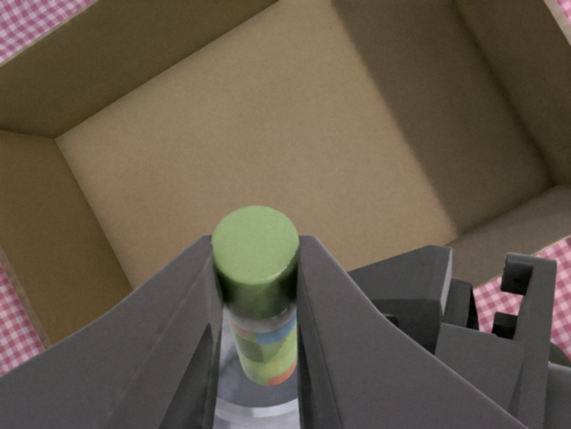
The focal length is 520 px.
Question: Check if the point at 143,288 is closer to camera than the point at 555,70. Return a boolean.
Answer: true

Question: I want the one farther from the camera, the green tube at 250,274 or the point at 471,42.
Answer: the point at 471,42

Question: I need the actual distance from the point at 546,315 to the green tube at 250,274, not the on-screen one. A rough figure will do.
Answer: approximately 10 centimetres

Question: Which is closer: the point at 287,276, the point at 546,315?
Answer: the point at 287,276

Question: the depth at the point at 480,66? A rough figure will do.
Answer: approximately 33 centimetres

